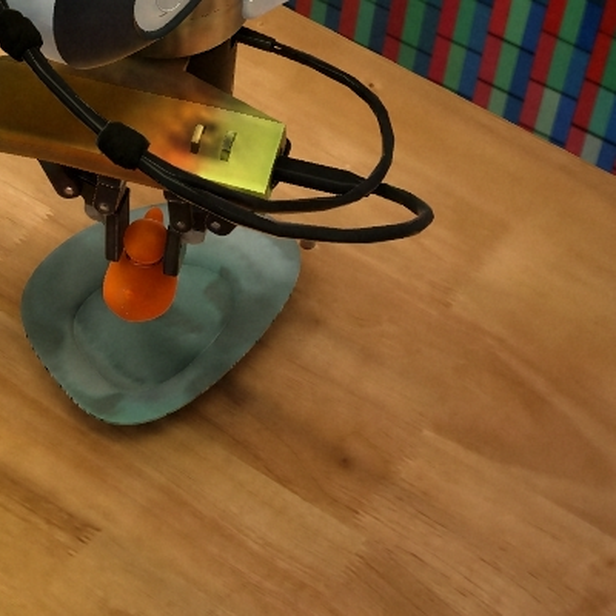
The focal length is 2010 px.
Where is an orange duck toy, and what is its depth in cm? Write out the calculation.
Position in the image: (136, 284)
Edges: (126, 228), (148, 320)
Apparent span = sqrt((148 - 126)^2 + (320 - 228)^2) = 95 px
Real span: about 5.0 cm
Distance = focal length * real span / apparent span = 2010 * 5.0 / 95 = 105.8 cm
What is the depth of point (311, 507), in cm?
102.8
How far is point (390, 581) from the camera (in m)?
1.001
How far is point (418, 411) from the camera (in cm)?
106.7
